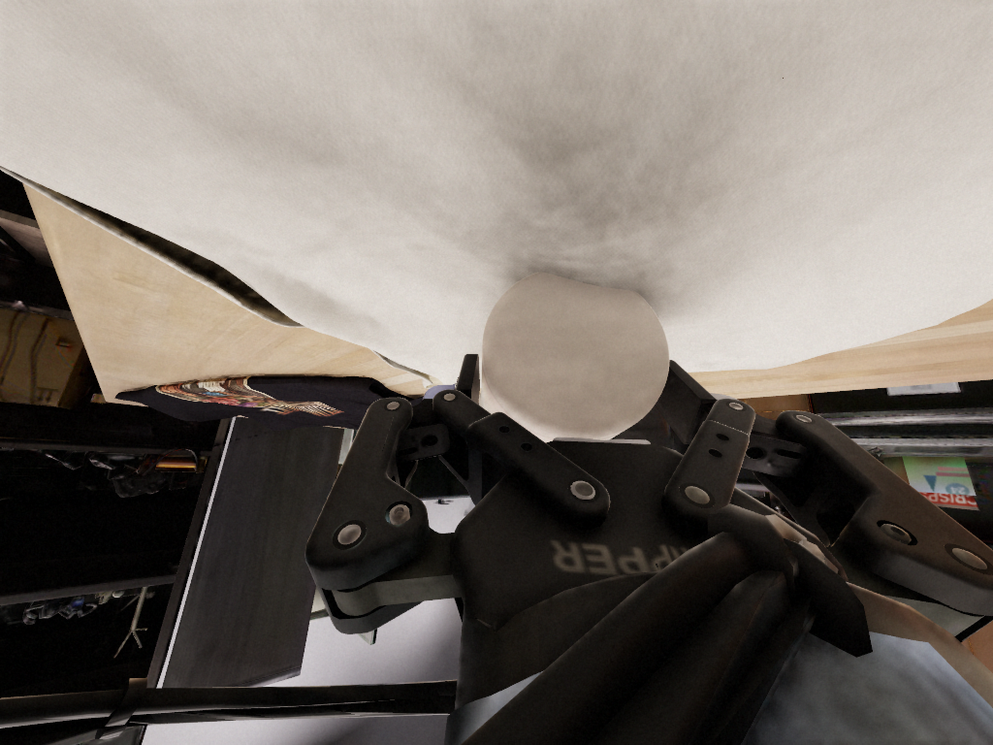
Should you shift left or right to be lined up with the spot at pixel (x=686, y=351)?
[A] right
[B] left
[A] right
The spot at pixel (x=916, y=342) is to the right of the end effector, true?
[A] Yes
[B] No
[A] Yes
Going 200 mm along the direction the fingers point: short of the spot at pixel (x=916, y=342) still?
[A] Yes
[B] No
[B] No
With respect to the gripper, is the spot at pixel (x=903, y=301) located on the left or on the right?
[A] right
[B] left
[A] right
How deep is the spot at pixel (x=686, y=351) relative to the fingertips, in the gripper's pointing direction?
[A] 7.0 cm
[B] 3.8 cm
[A] 7.0 cm
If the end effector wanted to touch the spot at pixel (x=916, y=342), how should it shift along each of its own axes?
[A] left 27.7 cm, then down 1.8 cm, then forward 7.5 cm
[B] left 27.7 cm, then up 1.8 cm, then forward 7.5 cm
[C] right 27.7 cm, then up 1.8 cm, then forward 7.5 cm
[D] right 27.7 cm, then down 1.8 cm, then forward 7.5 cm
[D] right 27.7 cm, then down 1.8 cm, then forward 7.5 cm
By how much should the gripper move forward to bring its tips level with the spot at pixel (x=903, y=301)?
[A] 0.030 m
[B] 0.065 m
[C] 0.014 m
[C] 0.014 m
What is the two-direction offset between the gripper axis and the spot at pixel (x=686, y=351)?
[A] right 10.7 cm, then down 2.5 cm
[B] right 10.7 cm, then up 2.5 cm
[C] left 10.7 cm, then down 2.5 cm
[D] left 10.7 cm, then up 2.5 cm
[A] right 10.7 cm, then down 2.5 cm
